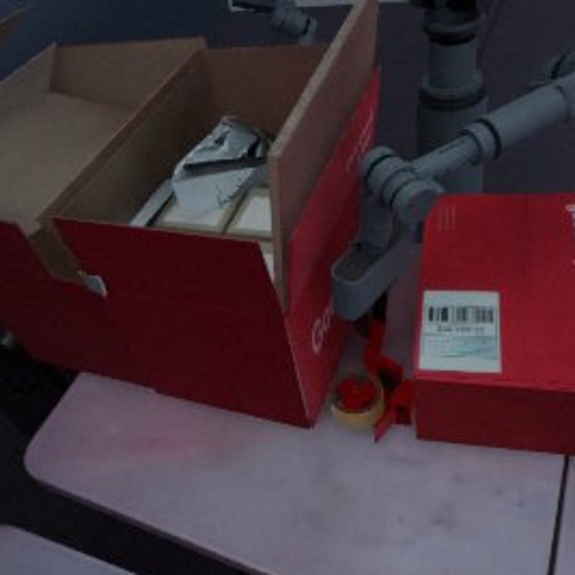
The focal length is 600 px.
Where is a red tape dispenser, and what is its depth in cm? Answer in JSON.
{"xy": [377, 395], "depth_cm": 98.0}
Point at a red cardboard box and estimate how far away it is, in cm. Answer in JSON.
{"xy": [548, 367], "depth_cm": 80.4}
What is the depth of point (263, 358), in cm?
89.6
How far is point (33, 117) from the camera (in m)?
1.166
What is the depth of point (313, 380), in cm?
96.5
